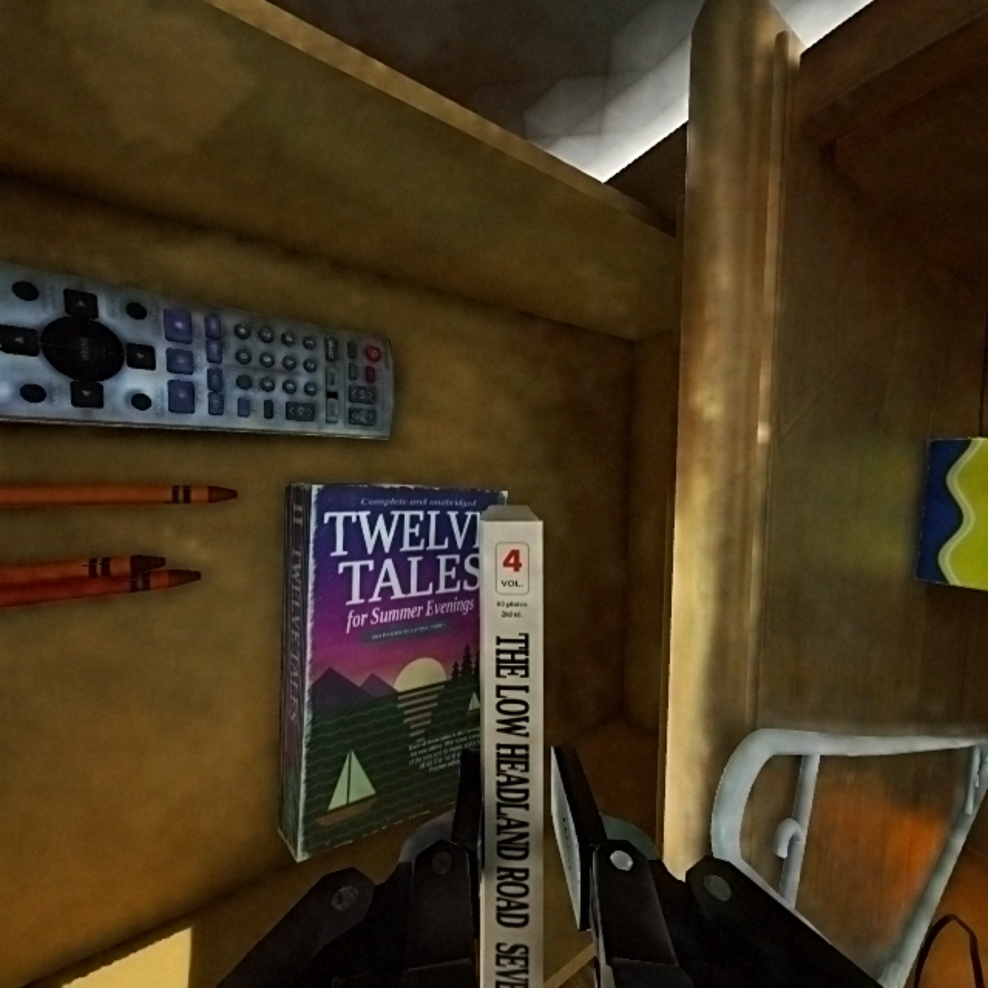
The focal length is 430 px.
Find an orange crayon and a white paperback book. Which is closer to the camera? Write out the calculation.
Orange crayon: pixel (128, 567), depth ~ 16.9 cm
White paperback book: pixel (508, 599), depth ~ 10.9 cm
Comparison: 10.9 < 16.9
Closer: white paperback book
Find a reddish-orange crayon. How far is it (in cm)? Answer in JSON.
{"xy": [68, 590], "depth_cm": 16.0}
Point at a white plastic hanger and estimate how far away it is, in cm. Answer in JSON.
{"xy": [794, 828], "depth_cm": 13.9}
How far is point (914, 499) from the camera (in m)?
0.210
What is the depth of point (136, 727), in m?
0.178
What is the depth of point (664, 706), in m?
0.181
